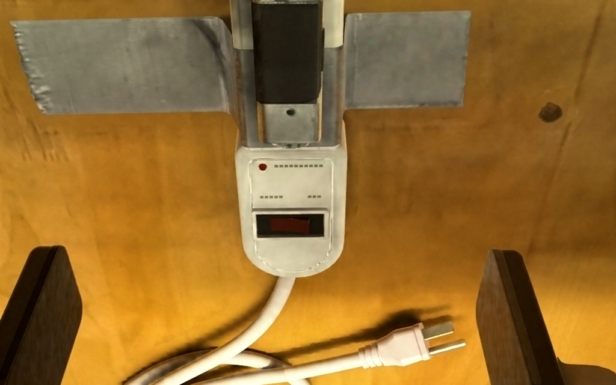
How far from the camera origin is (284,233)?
319 millimetres

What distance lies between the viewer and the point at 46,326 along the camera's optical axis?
0.134 metres

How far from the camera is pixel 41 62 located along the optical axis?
0.296m

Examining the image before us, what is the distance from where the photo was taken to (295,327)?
16.02 inches

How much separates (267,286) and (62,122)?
0.140 meters

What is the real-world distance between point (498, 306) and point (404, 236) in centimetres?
22.6

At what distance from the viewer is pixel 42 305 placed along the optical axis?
0.433 ft

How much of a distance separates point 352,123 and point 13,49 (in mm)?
148

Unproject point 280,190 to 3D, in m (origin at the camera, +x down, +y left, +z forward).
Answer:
(-0.001, 0.012, 0.304)

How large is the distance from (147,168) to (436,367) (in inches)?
8.69

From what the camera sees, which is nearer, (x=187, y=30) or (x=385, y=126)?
(x=187, y=30)

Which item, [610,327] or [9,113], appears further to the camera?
[610,327]

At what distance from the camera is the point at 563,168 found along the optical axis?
0.335 meters

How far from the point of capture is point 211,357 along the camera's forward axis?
39.3cm

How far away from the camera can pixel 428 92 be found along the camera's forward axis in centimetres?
30.7

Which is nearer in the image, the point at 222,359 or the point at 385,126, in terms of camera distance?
the point at 385,126

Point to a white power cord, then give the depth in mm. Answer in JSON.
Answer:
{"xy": [186, 367], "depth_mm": 399}

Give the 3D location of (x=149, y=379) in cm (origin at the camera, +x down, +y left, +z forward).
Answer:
(11.3, 9.6, 42.1)
